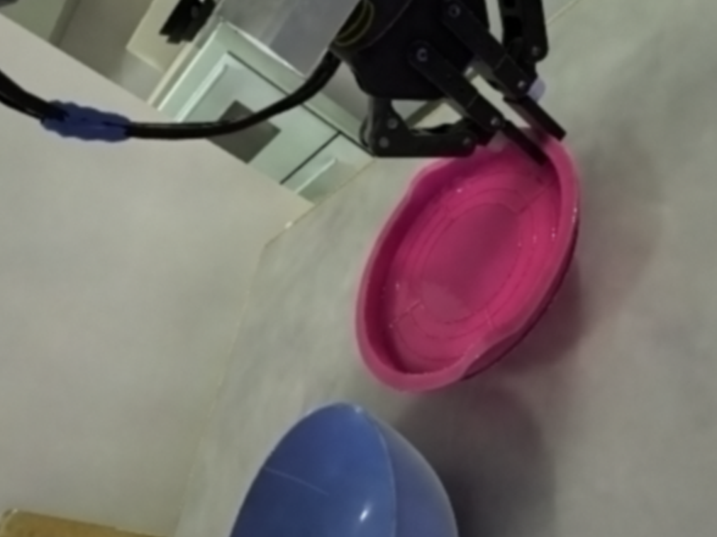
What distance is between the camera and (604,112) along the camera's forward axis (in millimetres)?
351

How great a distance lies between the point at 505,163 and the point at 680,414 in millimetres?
185

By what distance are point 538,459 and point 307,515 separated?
15.4 centimetres

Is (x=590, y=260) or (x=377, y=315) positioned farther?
(x=377, y=315)

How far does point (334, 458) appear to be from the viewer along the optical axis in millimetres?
351

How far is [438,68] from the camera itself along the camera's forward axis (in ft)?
0.87

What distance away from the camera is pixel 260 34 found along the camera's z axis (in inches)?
6.48

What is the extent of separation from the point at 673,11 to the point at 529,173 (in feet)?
0.51

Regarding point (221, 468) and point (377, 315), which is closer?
point (377, 315)

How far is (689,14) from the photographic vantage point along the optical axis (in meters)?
0.33

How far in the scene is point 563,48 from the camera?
423mm

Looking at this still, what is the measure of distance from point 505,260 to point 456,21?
0.13m

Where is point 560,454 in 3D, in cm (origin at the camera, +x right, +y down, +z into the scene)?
(10.1, 9.1, 26.9)

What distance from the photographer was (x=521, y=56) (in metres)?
0.28

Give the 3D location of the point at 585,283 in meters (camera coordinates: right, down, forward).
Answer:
(0.130, 0.008, 0.302)

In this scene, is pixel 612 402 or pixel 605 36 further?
pixel 605 36

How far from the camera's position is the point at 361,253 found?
542 mm

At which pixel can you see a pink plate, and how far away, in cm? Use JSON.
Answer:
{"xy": [468, 244], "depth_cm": 34.3}
